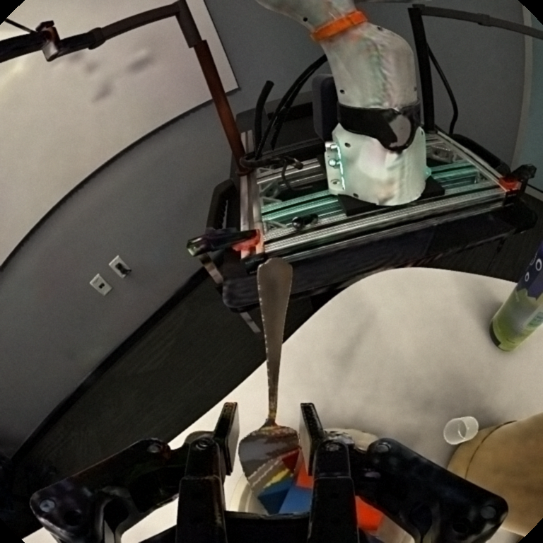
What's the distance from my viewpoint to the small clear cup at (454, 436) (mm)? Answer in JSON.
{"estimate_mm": 151}
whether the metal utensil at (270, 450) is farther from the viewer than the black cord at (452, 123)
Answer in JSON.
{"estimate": false}
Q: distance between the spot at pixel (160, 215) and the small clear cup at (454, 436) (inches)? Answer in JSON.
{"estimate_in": 52.5}
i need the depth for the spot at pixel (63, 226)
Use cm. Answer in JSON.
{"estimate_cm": 85.3}
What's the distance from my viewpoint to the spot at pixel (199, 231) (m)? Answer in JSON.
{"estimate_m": 1.381}
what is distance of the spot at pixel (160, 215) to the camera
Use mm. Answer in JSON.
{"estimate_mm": 1179}
